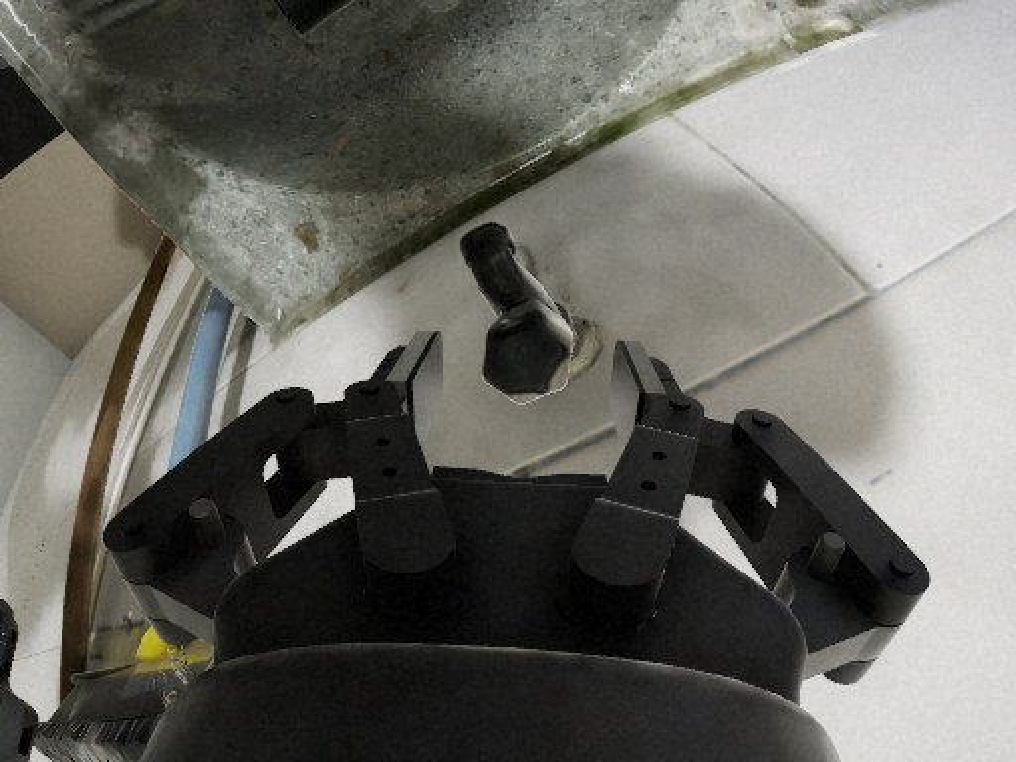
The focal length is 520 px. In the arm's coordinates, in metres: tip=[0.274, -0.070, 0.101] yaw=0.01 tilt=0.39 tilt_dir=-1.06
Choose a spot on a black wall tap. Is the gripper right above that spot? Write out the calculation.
Black wall tap: at (489, 272)
Spot straight below the gripper: (520, 343)
Error right in the image ~ -0.006 m
Error up in the image ~ 0.005 m
Image right, in the arm's axes = (cos(yaw), sin(yaw)) = (cos(0.01), sin(0.01)) = (1.000, 0.010)
Image up, in the arm's axes = (-sin(yaw), cos(yaw)) = (-0.010, 1.000)
Move = error right * image right + error up * image up = -0.006 * (1.000, 0.010) + 0.005 * (-0.010, 1.000) = (-0.006, 0.005) m
New position = tip + move = (0.274, -0.070) + (-0.006, 0.005) = (0.268, -0.065) m
Distance to move = sqrt((-0.006)**2 + 0.005**2) = 0.008 m
Lined up (within 0.02 m)? 0.008 < 0.02, so yes
